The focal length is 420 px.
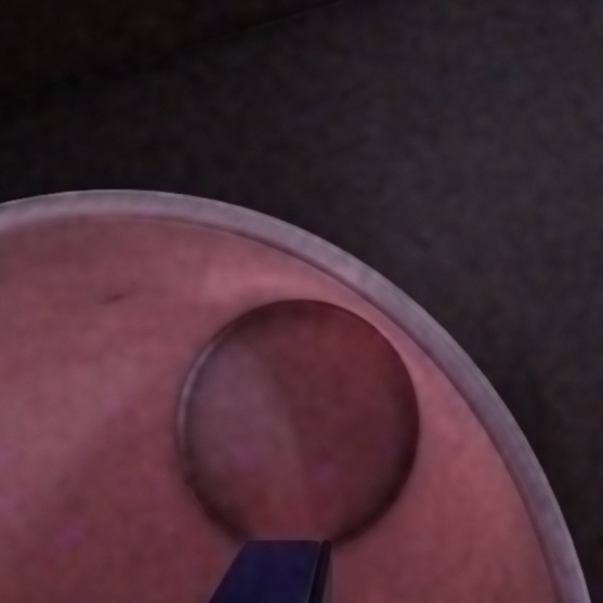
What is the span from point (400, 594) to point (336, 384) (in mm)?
56

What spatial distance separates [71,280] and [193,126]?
0.11m

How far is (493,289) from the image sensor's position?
12.7 cm

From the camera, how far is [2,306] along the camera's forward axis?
2.26 inches

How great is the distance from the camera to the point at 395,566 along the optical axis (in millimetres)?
95

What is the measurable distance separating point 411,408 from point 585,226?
83 mm

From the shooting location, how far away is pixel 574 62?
0.12 meters

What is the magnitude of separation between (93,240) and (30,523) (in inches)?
2.47

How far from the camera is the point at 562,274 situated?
12.3cm

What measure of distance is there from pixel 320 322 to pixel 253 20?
11.0 cm

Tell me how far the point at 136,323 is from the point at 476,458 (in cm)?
6.7

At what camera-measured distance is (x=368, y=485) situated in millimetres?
127

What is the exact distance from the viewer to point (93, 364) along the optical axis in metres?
0.09

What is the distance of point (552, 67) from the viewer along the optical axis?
0.413ft

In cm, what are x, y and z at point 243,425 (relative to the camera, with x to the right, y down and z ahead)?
(-1.5, 3.6, 13.5)

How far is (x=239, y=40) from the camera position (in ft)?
0.48

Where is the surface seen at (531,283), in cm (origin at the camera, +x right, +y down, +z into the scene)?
(7.7, -0.7, 12.5)

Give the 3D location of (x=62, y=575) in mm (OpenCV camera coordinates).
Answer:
(-40, 47, 89)
